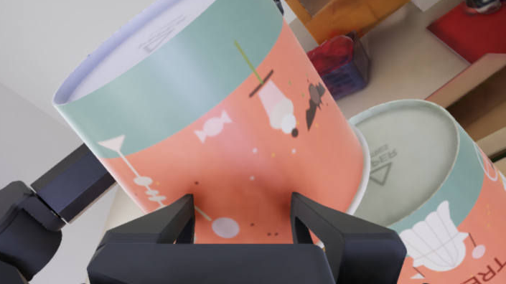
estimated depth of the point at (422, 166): 24.6 cm
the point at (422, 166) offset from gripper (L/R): 12.7 cm right
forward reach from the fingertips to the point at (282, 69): 1.7 cm
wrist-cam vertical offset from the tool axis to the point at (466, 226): 3.7 cm down
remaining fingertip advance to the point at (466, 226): 2.8 cm
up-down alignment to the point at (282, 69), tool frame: 6.6 cm up
